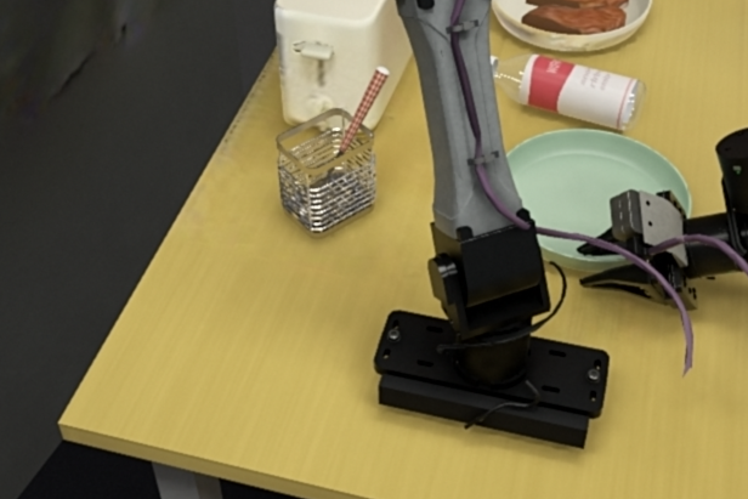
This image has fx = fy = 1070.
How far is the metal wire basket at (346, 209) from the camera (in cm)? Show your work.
True span ≈ 12.7 cm
Edges: (323, 113), (330, 234)
Span in the image = √((330 − 323)² + (234 − 113)²) = 121 px
Depth = focal length × true span ÷ span in the image = 1070 × 12.7 ÷ 121 = 112.3 cm
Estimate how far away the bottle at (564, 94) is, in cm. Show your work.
True span ≈ 5.8 cm
Edges: (560, 113), (573, 64)
Span in the image = √((573 − 560)² + (113 − 64)²) = 51 px
Depth = focal length × true span ÷ span in the image = 1070 × 5.8 ÷ 51 = 121.7 cm
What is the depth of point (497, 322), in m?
0.873
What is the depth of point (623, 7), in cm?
141.2
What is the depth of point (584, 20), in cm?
136.1
